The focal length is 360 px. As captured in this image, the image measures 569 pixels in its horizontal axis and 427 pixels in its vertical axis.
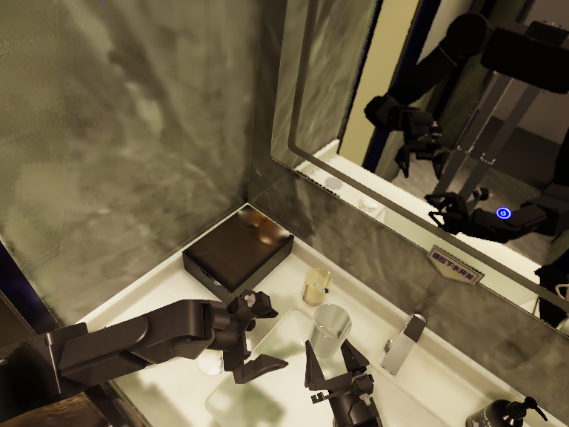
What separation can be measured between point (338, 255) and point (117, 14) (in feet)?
2.331

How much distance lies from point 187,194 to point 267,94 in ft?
0.989

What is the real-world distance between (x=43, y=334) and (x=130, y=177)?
0.977 ft

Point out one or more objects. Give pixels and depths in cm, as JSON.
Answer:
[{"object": "tap lever", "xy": [410, 332], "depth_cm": 74.3}, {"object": "dark brown box", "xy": [262, 244], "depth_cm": 97.7}, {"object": "clear tumbler", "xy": [334, 333], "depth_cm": 68.2}]

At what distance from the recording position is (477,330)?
2.570 feet

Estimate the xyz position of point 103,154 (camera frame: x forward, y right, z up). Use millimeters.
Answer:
(608, -309, 100)

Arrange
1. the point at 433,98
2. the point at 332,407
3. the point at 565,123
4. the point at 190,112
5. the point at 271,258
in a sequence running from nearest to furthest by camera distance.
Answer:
the point at 565,123
the point at 433,98
the point at 332,407
the point at 190,112
the point at 271,258

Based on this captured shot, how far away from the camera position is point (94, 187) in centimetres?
63.0

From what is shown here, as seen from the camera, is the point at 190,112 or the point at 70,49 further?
the point at 190,112

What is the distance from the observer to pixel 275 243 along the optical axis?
0.984m

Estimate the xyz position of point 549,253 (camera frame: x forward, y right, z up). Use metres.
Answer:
(0.579, 0.430, -0.064)

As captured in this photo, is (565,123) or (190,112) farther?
(190,112)

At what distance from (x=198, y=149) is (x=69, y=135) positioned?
0.288 m

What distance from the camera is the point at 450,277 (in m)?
0.726

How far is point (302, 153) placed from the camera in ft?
2.681

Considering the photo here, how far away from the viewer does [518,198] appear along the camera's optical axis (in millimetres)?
565

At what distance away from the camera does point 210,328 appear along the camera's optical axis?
53.7 cm

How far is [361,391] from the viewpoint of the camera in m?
0.535
